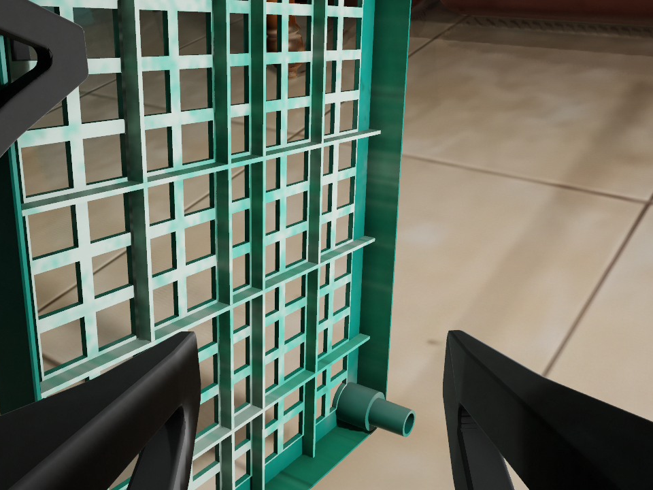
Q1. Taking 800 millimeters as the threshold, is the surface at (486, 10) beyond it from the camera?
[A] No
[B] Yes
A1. B

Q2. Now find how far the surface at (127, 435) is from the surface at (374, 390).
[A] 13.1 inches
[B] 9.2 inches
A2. A

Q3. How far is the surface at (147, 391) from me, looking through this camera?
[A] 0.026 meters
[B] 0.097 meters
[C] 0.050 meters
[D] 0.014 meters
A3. B

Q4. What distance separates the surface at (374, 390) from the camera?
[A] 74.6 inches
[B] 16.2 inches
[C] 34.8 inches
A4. B

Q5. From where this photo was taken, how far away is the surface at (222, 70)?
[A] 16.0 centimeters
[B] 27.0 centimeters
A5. B

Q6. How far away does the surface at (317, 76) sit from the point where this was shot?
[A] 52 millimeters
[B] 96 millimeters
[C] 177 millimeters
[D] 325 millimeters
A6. D

